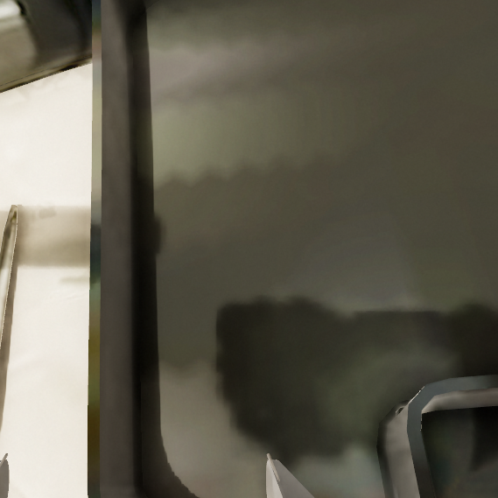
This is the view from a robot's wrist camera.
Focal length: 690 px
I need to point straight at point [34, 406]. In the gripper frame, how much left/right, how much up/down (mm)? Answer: 40 left / 53 down
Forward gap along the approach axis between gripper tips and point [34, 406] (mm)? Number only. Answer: 118
